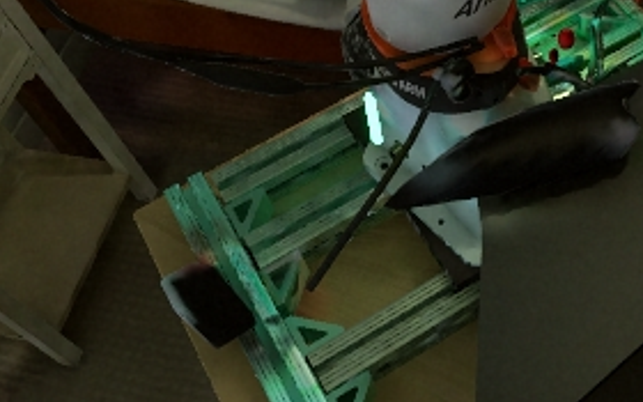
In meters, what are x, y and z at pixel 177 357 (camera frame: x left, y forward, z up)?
(0.237, 1.562, -0.266)

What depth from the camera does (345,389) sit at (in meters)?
0.69

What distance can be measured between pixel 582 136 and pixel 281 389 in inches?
12.34

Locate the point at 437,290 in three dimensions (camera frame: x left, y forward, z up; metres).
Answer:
(-0.095, 0.709, -0.073)

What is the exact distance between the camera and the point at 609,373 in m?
0.48

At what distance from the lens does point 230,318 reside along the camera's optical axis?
71.2 cm

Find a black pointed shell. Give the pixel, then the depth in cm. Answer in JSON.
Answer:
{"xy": [524, 152], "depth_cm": 53.1}

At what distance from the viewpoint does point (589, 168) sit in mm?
537

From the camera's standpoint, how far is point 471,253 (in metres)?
0.70

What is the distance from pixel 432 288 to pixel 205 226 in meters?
0.22

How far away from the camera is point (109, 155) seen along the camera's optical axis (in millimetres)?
1606

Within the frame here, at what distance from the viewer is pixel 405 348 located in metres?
0.70

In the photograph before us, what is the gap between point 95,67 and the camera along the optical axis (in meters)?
1.95
